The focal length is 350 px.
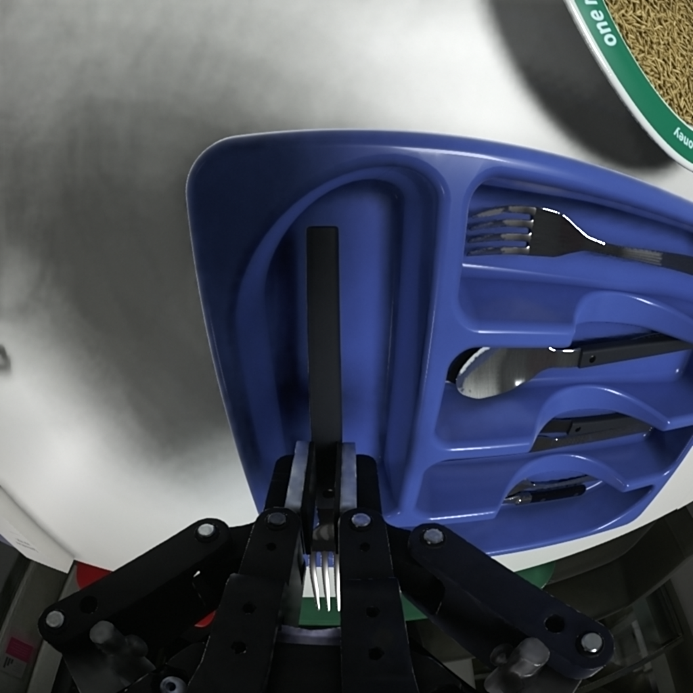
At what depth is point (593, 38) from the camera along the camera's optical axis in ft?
0.220

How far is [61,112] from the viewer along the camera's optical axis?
11.5cm

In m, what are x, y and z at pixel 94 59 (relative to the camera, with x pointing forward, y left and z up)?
(0.103, 0.132, 0.150)

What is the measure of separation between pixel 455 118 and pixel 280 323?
13.3cm

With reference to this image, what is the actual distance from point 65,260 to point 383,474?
24.7cm

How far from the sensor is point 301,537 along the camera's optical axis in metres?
0.093

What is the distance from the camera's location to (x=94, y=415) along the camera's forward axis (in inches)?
8.88

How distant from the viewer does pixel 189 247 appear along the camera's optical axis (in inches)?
6.32

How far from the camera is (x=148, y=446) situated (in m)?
0.239

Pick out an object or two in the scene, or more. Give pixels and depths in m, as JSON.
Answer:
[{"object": "ribbed fork", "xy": [560, 239], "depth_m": 0.147}, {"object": "black-handled spoon", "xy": [492, 367], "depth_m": 0.181}]

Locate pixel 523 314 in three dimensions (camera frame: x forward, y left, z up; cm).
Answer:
(13.5, -7.5, 1.4)

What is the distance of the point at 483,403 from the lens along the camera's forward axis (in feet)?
0.609

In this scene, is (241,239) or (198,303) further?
(198,303)

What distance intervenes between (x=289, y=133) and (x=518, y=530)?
1.033ft

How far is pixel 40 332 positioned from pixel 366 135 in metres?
0.256

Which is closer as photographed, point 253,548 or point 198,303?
point 253,548

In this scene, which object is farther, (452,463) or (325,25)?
(452,463)

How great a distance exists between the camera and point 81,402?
0.219 meters
